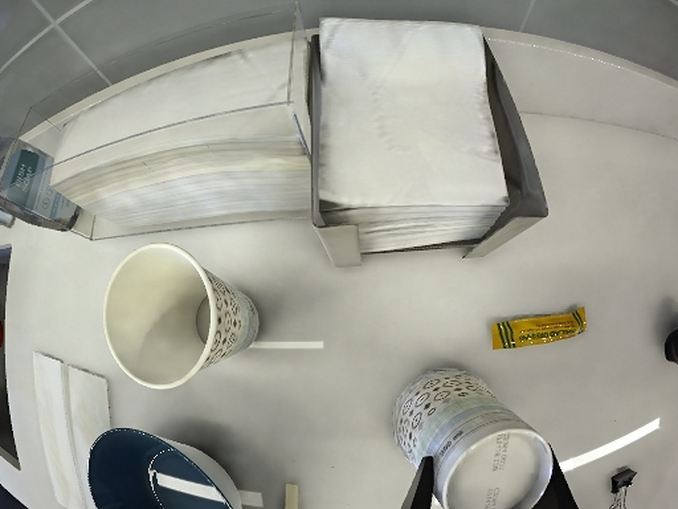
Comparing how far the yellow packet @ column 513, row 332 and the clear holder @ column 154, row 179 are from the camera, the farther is the yellow packet.
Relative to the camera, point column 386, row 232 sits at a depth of 23 centimetres.
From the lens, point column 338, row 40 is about 19 centimetres away.
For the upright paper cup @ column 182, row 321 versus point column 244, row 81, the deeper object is the upright paper cup @ column 182, row 321.
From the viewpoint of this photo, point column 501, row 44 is 20 centimetres away.
